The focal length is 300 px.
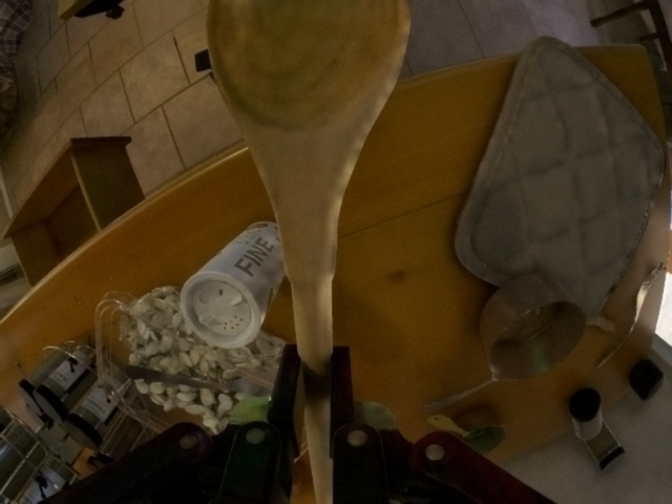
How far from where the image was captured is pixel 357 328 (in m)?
0.23

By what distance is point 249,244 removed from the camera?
15.5cm

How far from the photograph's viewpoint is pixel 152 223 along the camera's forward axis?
0.681ft

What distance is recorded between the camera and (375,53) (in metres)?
0.06

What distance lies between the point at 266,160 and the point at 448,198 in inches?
6.18

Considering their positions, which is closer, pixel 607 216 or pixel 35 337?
pixel 607 216

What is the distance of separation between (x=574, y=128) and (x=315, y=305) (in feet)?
0.74

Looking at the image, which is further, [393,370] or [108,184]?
[108,184]

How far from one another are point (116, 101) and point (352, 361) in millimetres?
1435

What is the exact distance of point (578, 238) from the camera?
18.6 centimetres

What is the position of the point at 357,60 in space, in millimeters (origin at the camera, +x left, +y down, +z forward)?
(-6, -50, 67)

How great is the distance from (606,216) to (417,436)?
0.960 ft

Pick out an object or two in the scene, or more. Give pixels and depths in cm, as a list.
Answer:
- white container [226,306]: 12.6 cm
- spice jar [607,441]: 22.5 cm
- pot holder [570,124]: 15.7 cm

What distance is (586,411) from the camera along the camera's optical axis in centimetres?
23.0

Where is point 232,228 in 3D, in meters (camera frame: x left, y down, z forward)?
(0.075, -0.017, 0.207)

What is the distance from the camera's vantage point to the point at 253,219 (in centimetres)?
20.4

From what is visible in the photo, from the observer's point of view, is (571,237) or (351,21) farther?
(571,237)

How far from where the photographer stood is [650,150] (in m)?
0.15
